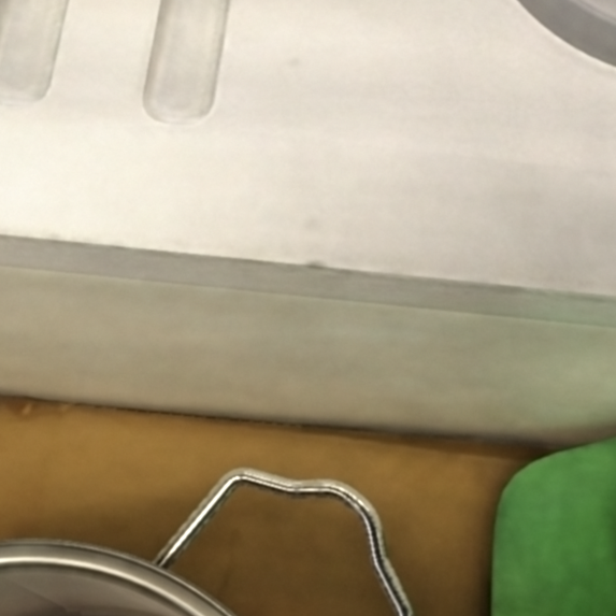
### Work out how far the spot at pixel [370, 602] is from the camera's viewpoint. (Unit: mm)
~194 millimetres

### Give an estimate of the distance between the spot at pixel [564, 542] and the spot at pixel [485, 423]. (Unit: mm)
~26 millimetres

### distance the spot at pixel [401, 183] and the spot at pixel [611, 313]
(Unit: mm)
~27 millimetres

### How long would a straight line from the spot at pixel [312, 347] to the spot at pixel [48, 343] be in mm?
~44 millimetres

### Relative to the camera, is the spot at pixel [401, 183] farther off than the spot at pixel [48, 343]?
No

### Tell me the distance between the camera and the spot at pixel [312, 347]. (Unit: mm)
~159 millimetres

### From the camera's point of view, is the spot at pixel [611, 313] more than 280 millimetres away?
No

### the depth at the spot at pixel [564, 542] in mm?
~187 millimetres

